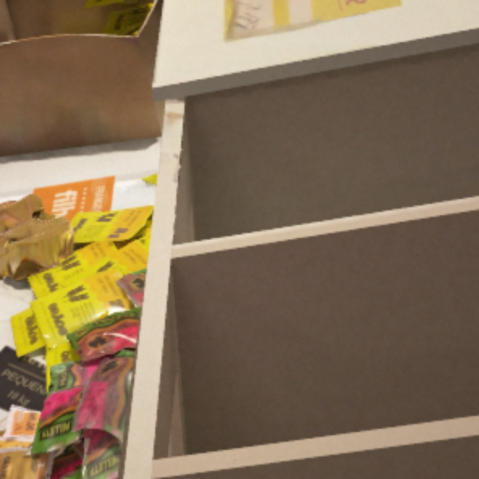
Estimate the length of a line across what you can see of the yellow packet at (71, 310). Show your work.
Physical size ≈ 9.8 cm
Edges: (38, 326), (122, 288)
Apparent size = sqrt((122 - 38)^2 + (326 - 288)^2) = 92 px
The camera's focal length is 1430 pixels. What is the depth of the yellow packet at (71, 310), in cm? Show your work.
Distance = focal length * physical size / apparent size = 1430 * 9.8 / 92 = 152.3 cm
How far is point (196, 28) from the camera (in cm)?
117.2
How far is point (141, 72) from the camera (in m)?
1.744
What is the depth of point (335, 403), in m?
1.012
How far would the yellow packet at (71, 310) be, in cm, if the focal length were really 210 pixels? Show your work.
Distance = focal length * physical size / apparent size = 210 * 9.8 / 92 = 22.4 cm
